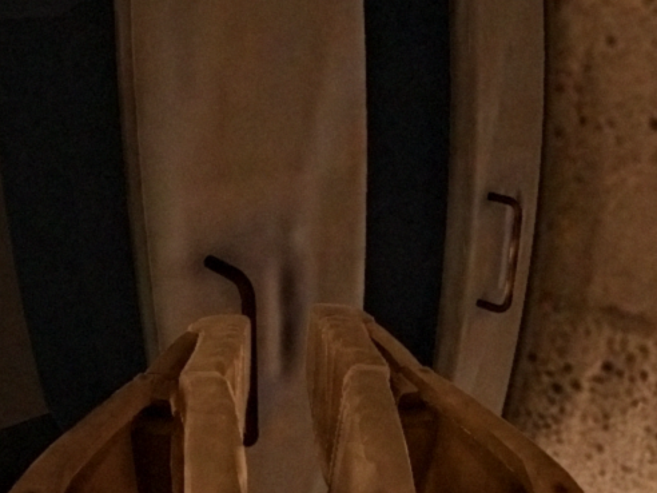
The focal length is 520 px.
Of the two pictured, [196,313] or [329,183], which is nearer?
[196,313]

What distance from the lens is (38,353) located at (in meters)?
0.61

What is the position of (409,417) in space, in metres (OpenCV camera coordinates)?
(0.016, 0.032, 0.095)

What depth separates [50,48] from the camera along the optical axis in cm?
54.5

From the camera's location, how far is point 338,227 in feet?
0.97

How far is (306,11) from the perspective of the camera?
24.7 cm

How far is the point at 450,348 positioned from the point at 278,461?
0.579 ft

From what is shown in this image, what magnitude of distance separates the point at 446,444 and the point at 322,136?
206mm

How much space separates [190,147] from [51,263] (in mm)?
496

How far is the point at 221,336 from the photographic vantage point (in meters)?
0.11

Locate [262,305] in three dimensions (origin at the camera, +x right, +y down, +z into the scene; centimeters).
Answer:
(-3.4, 3.0, 26.5)

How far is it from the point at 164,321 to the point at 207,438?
16.4 centimetres

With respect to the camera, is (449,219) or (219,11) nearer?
(219,11)

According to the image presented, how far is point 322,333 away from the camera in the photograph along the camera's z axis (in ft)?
0.37

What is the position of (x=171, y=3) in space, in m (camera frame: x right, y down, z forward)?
(-0.063, -0.103, 0.193)

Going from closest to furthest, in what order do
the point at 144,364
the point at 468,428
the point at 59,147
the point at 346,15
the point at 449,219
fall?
the point at 468,428 < the point at 346,15 < the point at 449,219 < the point at 144,364 < the point at 59,147

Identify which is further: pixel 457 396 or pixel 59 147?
pixel 59 147

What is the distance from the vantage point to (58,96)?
0.57 m

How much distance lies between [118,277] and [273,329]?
0.34 meters

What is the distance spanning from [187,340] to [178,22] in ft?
0.48

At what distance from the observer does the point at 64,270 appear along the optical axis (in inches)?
24.43

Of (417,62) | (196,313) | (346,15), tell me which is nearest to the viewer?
(196,313)

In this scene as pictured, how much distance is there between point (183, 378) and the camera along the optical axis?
92mm
